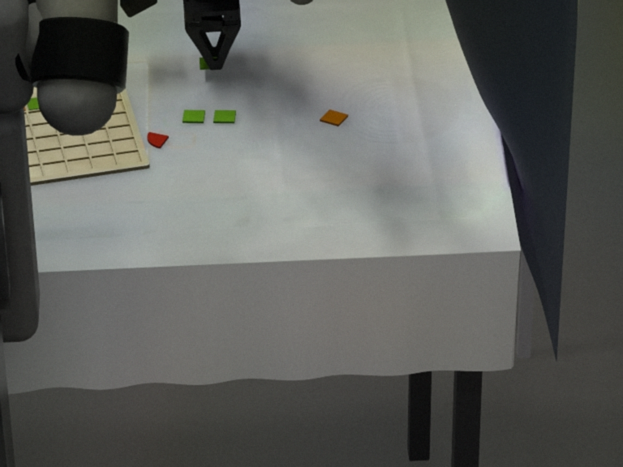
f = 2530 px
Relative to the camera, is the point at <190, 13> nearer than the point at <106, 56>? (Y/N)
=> N
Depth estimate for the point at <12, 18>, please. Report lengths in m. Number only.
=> 2.49
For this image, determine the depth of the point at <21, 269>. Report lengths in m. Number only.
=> 2.65
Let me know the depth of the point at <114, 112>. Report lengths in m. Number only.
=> 3.06
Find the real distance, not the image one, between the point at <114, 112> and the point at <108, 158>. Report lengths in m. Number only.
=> 0.10
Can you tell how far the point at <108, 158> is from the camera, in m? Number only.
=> 2.98
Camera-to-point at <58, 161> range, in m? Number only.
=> 2.97
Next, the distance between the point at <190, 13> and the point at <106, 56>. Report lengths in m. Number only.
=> 0.53
